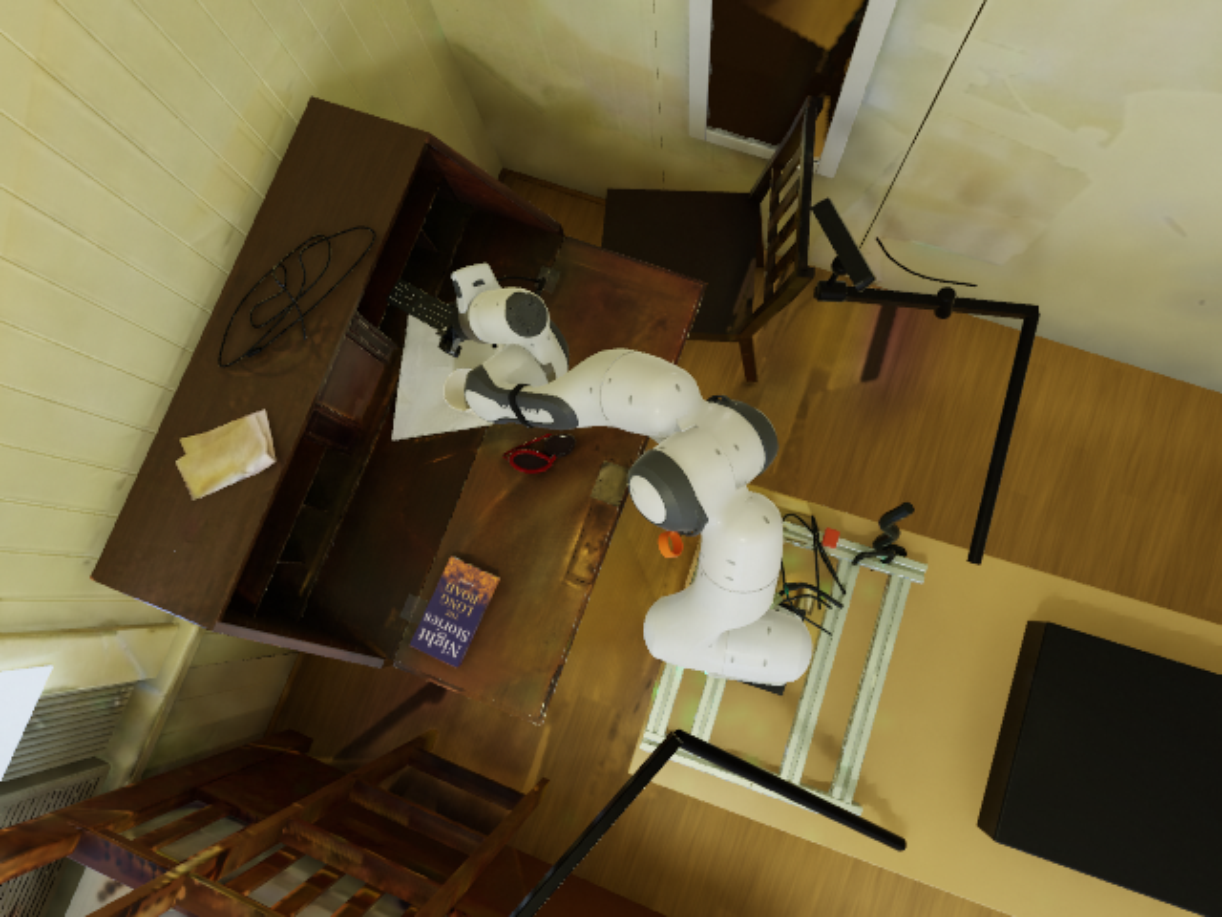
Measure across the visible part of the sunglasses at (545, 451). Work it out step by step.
Actual size ≈ 13.8 cm
Opposite edges: (512, 465), (574, 440)
Apparent size = √((574 − 512)² + (465 − 440)²) = 67 px
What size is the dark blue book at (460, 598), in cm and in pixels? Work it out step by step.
Actual size ≈ 19.2 cm
Opposite edges: (434, 657), (475, 567)
Apparent size = √((475 − 434)² + (657 − 567)²) = 99 px
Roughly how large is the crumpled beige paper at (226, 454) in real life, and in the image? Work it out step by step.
Actual size ≈ 18.3 cm
Opposite edges: (180, 471), (271, 439)
Apparent size = √((271 − 180)² + (471 − 439)²) = 96 px
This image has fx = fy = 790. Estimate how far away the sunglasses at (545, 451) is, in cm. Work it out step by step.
Depth = focal length × actual size ÷ apparent size = 790 × 13.8 ÷ 67 = 162.7 cm
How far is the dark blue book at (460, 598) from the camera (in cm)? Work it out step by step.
Depth = focal length × actual size ÷ apparent size = 790 × 19.2 ÷ 99 = 153.2 cm
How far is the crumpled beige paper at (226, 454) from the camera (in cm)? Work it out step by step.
Depth = focal length × actual size ÷ apparent size = 790 × 18.3 ÷ 96 = 150.6 cm
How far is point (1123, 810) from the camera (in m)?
1.367
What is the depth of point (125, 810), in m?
1.600
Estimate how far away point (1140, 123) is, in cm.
144.9
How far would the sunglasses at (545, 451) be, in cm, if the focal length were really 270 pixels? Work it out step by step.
Depth = focal length × actual size ÷ apparent size = 270 × 13.8 ÷ 67 = 55.6 cm
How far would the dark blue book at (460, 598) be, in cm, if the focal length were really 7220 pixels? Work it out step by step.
Depth = focal length × actual size ÷ apparent size = 7220 × 19.2 ÷ 99 = 1400.2 cm
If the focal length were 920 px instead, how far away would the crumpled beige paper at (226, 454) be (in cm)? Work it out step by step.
Depth = focal length × actual size ÷ apparent size = 920 × 18.3 ÷ 96 = 175.4 cm
